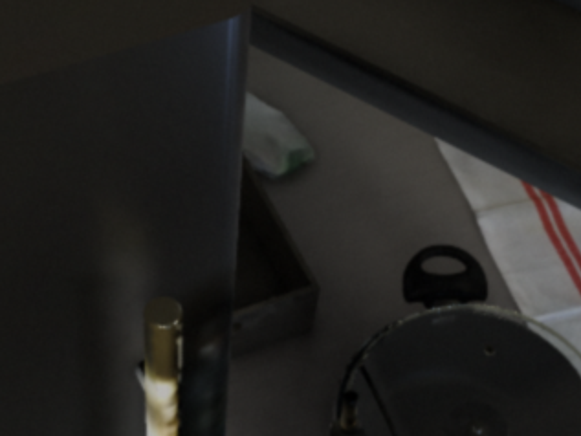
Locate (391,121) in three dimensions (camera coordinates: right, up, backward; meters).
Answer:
(0.115, 0.110, -1.678)

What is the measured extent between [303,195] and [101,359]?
825mm

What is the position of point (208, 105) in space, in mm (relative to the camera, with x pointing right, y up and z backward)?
(-37, 51, -675)

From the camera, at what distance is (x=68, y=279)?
2.377 ft

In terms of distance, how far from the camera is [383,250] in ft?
5.13

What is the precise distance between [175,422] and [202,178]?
0.16m

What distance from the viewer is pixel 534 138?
4.002 ft

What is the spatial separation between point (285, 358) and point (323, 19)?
1.197 ft

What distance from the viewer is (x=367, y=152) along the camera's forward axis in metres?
1.65

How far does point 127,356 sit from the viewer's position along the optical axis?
0.80 metres

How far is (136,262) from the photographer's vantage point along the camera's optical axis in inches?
29.15

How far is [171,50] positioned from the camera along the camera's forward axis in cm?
63.6

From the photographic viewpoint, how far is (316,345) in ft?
4.87

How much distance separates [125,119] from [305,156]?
97.1 cm

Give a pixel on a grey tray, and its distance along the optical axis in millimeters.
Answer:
(405, 0), 1302 millimeters
